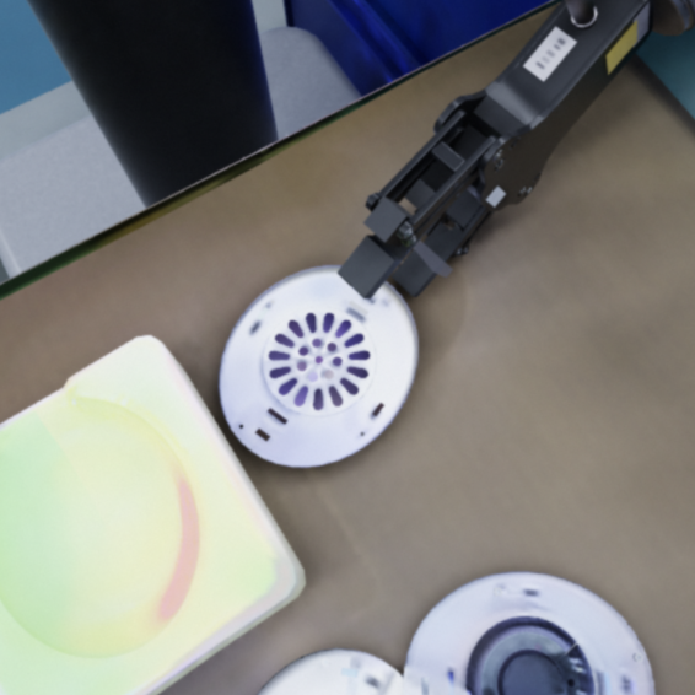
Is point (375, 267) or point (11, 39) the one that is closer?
point (375, 267)

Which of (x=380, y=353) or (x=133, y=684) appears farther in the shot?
(x=380, y=353)

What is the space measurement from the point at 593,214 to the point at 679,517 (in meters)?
0.148

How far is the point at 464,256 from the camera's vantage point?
1.198ft

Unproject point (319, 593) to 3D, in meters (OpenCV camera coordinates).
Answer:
(-0.011, 0.102, 0.320)

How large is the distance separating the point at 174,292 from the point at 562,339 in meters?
0.186

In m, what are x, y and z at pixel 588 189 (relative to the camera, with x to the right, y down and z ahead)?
(0.122, -0.080, 0.375)

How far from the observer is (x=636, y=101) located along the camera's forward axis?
1.280 feet

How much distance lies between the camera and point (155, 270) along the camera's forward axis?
14.44 inches

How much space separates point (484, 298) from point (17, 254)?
0.678m

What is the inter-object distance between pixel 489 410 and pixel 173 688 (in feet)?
0.572

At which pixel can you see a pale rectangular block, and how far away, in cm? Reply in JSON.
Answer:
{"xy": [6, 533], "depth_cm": 30.2}

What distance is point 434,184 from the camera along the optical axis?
0.274 metres

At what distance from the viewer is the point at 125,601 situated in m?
0.299

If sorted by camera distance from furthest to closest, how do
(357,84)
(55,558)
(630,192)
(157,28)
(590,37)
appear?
(357,84) > (157,28) > (630,192) > (55,558) > (590,37)

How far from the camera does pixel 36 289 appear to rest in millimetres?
365

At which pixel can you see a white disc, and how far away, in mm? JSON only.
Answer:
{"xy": [313, 328], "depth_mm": 344}

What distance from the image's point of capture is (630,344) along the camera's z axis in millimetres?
349

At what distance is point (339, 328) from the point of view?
34.3 cm
